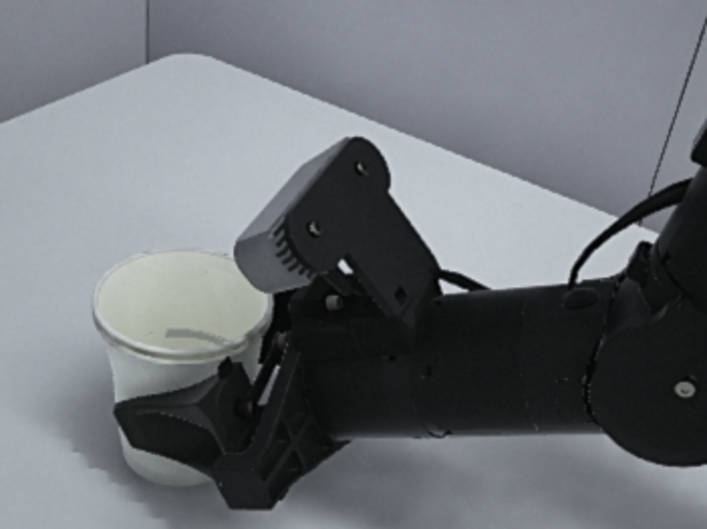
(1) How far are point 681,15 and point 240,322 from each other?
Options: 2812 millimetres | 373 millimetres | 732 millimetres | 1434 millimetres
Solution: 373 millimetres
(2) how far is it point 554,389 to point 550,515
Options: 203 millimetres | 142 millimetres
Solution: 142 millimetres
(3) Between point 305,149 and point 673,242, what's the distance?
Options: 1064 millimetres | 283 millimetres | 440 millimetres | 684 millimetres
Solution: 440 millimetres
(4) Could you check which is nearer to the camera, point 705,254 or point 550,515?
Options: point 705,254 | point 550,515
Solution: point 705,254
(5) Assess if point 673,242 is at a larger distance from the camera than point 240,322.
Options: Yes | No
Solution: No
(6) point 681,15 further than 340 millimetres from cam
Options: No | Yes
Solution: Yes
